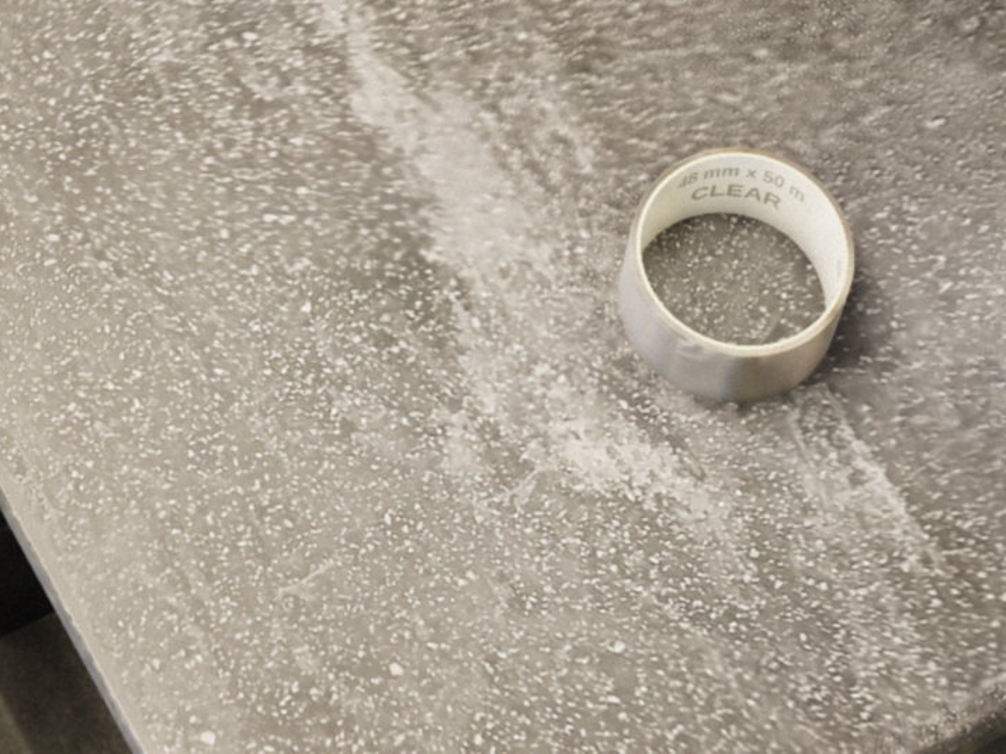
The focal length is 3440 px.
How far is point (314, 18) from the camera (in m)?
1.364
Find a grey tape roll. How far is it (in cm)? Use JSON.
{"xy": [701, 368], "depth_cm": 128.4}
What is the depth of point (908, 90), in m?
1.360
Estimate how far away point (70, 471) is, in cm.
129.4
